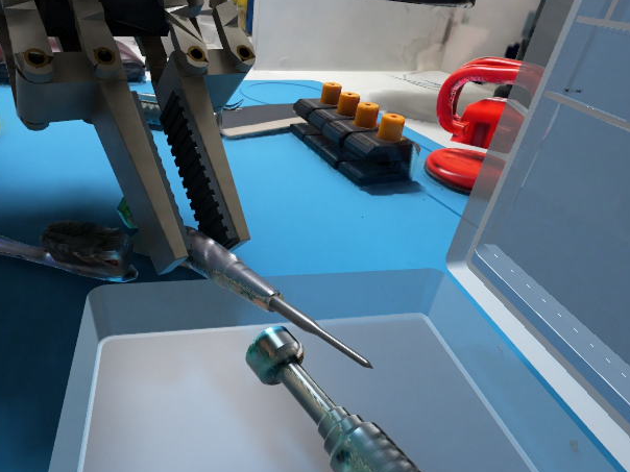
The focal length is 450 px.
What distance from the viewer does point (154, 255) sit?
0.137m

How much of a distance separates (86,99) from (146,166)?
3.1 centimetres

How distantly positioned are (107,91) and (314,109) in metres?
0.185

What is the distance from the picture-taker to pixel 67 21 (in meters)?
0.141

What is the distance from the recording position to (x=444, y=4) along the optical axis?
0.349 meters

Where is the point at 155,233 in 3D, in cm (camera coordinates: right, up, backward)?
(-4.8, 0.1, -13.0)

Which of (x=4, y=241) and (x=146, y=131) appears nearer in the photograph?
(x=146, y=131)

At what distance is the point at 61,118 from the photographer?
0.137 m

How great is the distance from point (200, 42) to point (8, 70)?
6.2 cm

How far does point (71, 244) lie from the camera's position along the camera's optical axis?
0.137m

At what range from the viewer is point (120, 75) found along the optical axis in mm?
131

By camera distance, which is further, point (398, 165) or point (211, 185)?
point (398, 165)

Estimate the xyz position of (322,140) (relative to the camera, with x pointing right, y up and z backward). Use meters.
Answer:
(0.004, 0.064, -0.300)

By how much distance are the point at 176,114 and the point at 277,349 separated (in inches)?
3.27

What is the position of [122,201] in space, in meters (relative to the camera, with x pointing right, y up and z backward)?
(-0.079, 0.014, -0.178)

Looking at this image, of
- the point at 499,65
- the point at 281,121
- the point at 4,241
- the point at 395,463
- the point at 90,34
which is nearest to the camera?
the point at 395,463

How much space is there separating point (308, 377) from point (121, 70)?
10.5 centimetres

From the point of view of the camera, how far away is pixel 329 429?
0.106 metres

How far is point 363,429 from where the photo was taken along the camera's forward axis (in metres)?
0.102

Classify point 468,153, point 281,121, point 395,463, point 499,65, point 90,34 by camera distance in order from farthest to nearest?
point 281,121 → point 468,153 → point 499,65 → point 90,34 → point 395,463

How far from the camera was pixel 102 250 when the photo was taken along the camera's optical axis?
13.6cm

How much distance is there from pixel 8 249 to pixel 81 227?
3.4 centimetres

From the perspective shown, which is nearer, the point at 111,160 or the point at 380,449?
the point at 380,449
